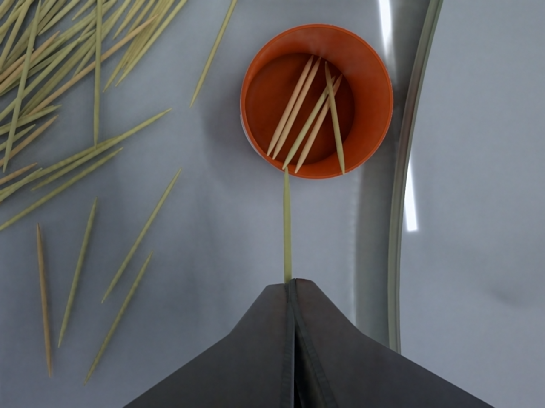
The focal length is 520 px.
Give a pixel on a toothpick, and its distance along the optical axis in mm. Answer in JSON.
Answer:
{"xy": [286, 203], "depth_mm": 123}

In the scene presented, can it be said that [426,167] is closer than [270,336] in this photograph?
No

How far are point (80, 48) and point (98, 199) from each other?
0.181ft

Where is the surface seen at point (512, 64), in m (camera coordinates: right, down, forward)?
(0.080, -0.046, 0.173)

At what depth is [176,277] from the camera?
0.669ft

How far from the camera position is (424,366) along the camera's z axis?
0.185 meters

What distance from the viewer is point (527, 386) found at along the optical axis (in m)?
0.189

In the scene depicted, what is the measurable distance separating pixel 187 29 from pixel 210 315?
0.361ft

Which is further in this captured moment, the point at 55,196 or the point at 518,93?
the point at 55,196

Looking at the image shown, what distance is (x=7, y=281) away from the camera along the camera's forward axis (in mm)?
200

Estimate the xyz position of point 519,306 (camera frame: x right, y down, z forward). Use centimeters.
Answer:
(8.7, 3.6, 18.5)

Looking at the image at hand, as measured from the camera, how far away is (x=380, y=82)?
160 millimetres

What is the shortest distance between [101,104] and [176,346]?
9.8 centimetres

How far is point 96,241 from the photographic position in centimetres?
20.0

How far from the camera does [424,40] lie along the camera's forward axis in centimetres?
17.4

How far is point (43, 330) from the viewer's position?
20.3 centimetres

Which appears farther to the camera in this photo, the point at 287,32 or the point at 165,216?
the point at 165,216

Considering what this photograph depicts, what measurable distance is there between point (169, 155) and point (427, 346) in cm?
11.7
